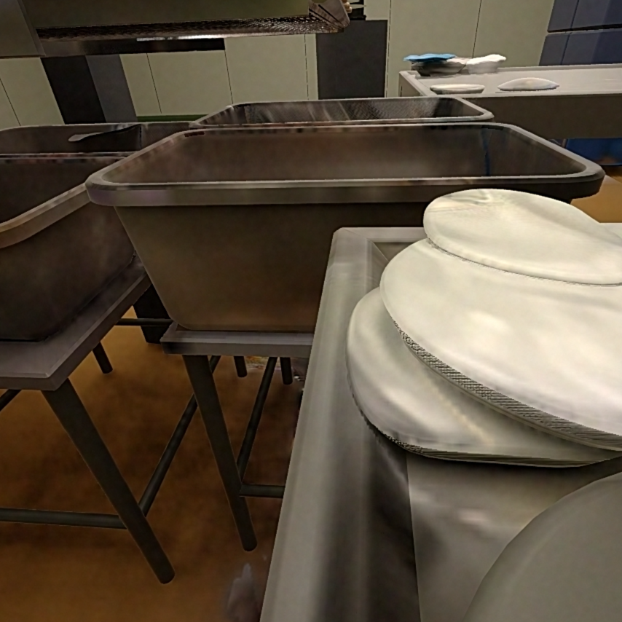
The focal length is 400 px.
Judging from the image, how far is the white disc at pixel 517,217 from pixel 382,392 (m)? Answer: 0.161 metres
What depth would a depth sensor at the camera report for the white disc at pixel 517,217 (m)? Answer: 0.252 metres
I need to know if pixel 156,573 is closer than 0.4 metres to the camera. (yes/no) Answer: no
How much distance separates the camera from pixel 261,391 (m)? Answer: 1.023 metres
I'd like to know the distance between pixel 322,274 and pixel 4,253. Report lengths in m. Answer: 0.365 metres
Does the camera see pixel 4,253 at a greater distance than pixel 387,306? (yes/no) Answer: yes
